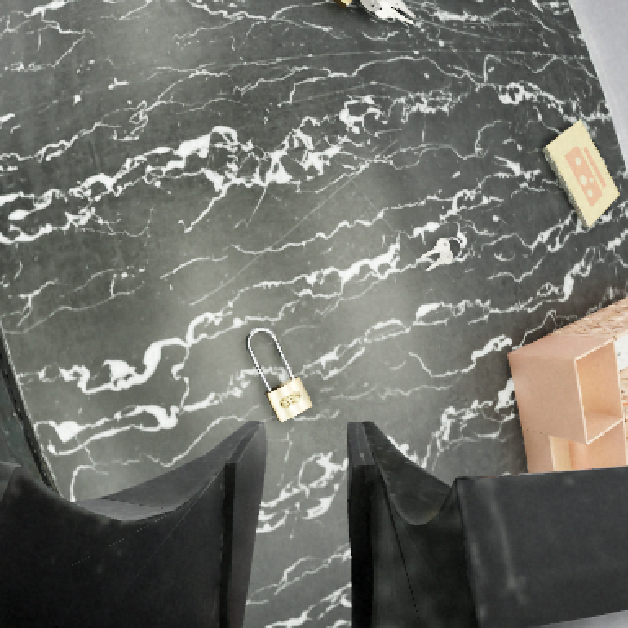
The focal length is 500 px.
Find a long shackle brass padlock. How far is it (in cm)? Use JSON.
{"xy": [278, 397], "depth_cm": 37.8}
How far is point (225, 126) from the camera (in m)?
0.370
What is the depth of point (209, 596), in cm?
8.8
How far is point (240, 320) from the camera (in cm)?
37.7
